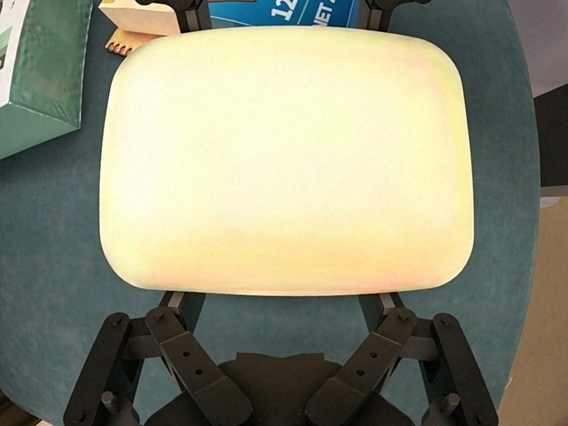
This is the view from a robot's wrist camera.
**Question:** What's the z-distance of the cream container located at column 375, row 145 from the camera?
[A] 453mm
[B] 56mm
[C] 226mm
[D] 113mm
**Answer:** D

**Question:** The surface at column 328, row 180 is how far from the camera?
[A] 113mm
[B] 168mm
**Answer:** A

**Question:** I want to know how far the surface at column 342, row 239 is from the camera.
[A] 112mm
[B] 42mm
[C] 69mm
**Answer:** A

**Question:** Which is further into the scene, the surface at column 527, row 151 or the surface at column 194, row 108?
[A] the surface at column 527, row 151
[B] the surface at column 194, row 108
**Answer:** A

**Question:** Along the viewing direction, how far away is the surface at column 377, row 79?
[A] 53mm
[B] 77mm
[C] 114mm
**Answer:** C

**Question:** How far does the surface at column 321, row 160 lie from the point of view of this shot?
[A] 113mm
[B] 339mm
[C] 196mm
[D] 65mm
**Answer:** A

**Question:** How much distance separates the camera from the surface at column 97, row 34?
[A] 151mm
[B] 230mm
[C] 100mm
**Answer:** B

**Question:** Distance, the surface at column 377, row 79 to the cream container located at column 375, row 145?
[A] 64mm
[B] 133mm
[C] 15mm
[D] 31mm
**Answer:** D

